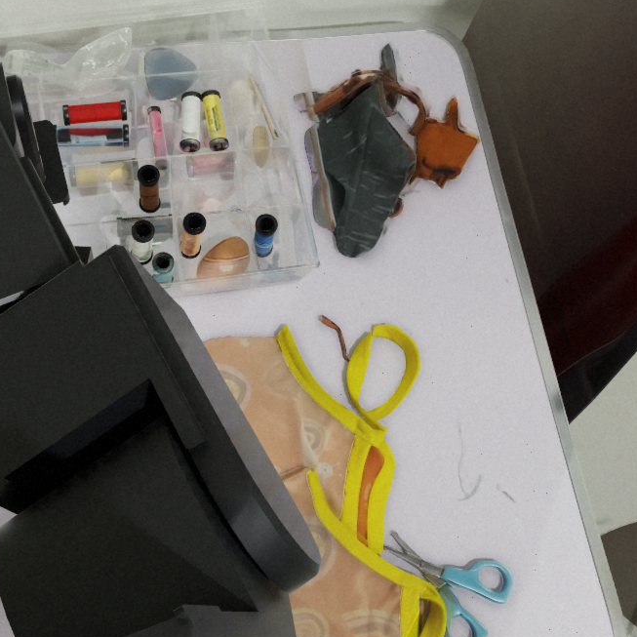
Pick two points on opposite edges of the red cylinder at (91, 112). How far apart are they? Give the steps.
Physical span ≈ 5.6 cm
Endpoints: (63, 115), (126, 110)
Apparent span = √((126 - 63)² + (115 - 110)²) = 63 px
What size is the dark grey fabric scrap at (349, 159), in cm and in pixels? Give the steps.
Physical span ≈ 11.5 cm
Endpoints: (326, 117), (385, 224)
Apparent span = √((385 - 326)² + (224 - 117)²) = 122 px
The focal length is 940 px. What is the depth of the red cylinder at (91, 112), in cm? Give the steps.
Depth = focal length × physical span / apparent span = 940 × 5.6 / 63 = 83.6 cm
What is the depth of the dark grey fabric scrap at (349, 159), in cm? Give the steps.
Depth = focal length × physical span / apparent span = 940 × 11.5 / 122 = 88.6 cm
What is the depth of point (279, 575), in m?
0.361
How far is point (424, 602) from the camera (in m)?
0.695
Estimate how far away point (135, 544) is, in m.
0.351
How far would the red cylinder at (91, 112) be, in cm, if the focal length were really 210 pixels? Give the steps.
Depth = focal length × physical span / apparent span = 210 × 5.6 / 63 = 18.7 cm
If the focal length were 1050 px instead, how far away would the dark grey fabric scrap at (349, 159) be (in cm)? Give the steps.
Depth = focal length × physical span / apparent span = 1050 × 11.5 / 122 = 99.0 cm
